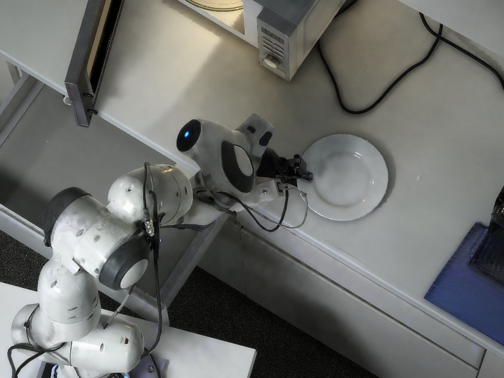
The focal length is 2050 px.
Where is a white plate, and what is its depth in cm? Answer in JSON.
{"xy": [347, 157], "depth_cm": 426.2}
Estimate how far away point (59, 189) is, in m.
4.470
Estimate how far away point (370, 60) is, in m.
4.339
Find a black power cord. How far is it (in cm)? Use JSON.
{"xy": [357, 112], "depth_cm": 428.6}
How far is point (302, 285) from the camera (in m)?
4.580
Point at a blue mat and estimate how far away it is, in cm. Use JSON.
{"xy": [453, 297], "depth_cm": 415.7}
